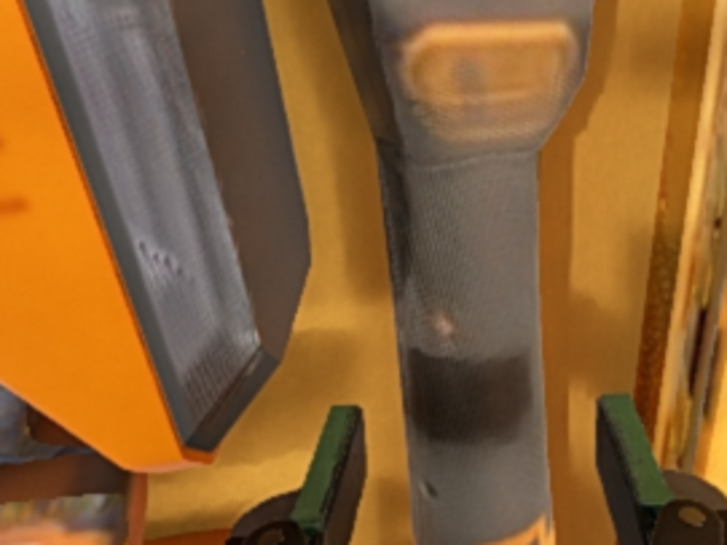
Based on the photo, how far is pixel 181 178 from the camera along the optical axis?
0.337 feet

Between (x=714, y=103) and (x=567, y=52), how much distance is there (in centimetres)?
4.3

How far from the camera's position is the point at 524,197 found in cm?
15.5

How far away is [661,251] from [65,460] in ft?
0.545

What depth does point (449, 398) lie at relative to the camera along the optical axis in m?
0.175

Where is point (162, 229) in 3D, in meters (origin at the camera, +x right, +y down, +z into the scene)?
(-0.031, -0.007, 0.105)

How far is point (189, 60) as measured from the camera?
0.325 ft

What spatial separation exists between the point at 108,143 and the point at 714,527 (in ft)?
0.399

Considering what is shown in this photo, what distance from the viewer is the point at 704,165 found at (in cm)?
14.0

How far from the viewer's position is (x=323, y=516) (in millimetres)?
117

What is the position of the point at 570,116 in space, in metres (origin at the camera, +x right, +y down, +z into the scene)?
(0.077, -0.056, 0.192)

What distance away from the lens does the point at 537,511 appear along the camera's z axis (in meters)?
0.194

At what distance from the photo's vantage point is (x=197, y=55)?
0.103 metres

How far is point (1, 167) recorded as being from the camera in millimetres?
100

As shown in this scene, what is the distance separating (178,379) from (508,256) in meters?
0.089

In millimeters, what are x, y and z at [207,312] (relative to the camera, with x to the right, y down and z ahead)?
(-25, 7, 112)
